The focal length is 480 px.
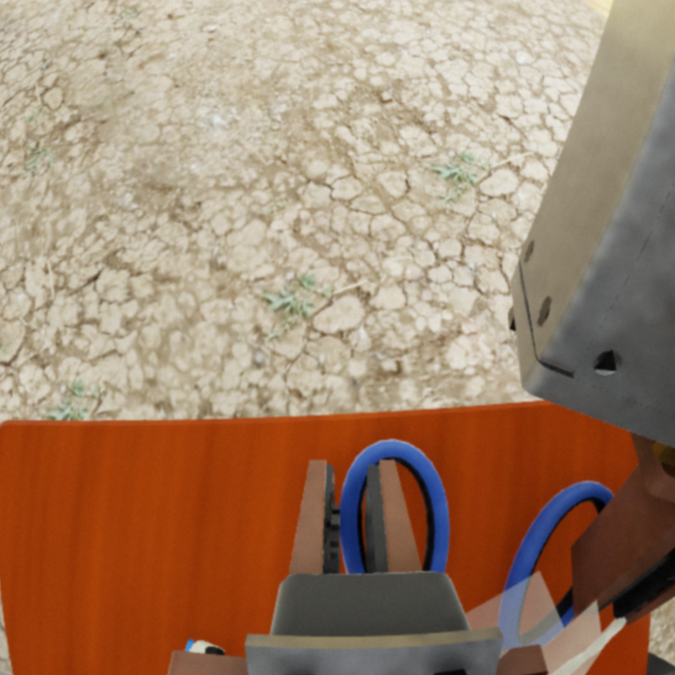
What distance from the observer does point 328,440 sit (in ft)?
0.502

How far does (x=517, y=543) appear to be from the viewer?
143 millimetres

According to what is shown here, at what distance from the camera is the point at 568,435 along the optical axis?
0.152m

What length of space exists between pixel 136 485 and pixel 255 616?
6.0 centimetres

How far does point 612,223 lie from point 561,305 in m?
0.015

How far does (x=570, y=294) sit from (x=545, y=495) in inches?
4.44

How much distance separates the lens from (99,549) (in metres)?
0.142

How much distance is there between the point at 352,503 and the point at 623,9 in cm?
13.8

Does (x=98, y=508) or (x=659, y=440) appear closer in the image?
(x=659, y=440)

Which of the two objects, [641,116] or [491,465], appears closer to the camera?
[641,116]

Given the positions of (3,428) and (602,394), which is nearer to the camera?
(602,394)

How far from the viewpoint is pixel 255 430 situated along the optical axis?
0.154 metres

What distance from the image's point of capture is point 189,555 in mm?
143

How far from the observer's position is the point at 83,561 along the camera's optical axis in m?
0.141

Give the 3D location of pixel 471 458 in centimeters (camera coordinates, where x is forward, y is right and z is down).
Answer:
(15.1, 4.5, 4.0)

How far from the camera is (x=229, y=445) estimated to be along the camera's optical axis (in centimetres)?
15.3

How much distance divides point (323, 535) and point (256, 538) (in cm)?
5.1

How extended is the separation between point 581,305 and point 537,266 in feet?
0.082

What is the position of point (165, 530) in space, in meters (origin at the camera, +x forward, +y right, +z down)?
(0.145, -0.059, 0.065)

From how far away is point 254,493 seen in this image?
148mm

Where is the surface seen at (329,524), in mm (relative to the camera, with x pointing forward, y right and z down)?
(107, -2, 44)
